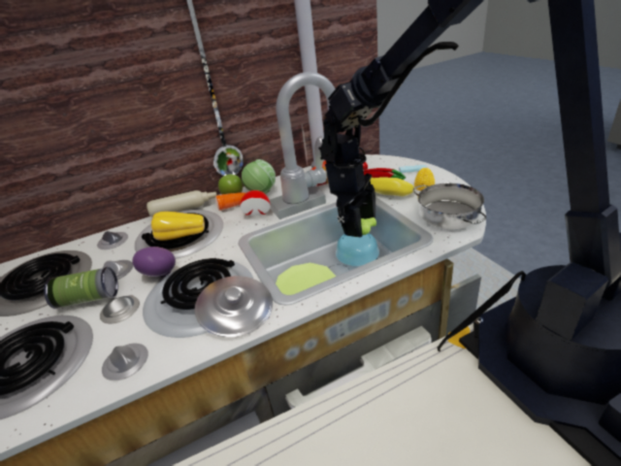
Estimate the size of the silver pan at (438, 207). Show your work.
True size ≈ 9.6 cm
Opposite edges: (419, 208), (482, 203)
Size in the image = √((482 - 419)² + (208 - 203)²) = 63 px
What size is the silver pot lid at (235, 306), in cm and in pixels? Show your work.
True size ≈ 9.7 cm
Opposite edges: (195, 306), (272, 306)
Size in the image = 272 - 195 = 77 px
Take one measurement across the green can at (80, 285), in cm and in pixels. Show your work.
True size ≈ 4.2 cm
Opposite edges: (78, 272), (83, 302)
Size in the image = √((83 - 78)² + (302 - 272)²) = 30 px
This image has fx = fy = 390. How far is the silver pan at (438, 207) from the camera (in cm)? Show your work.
Distance = focal length × true size / size in the image = 390 × 9.6 / 63 = 59.4 cm
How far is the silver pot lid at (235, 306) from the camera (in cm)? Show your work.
Distance = focal length × true size / size in the image = 390 × 9.7 / 77 = 49.1 cm
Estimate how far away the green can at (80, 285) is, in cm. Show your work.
Distance = focal length × true size / size in the image = 390 × 4.2 / 30 = 54.6 cm
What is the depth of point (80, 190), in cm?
67.8
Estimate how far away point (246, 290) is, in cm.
50.1
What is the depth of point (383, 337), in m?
0.592
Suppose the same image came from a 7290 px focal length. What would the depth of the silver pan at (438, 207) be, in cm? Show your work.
Distance = focal length × true size / size in the image = 7290 × 9.6 / 63 = 1110.9 cm
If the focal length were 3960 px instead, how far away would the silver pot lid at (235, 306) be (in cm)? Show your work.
Distance = focal length × true size / size in the image = 3960 × 9.7 / 77 = 498.9 cm
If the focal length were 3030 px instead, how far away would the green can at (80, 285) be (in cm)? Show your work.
Distance = focal length × true size / size in the image = 3030 × 4.2 / 30 = 424.2 cm
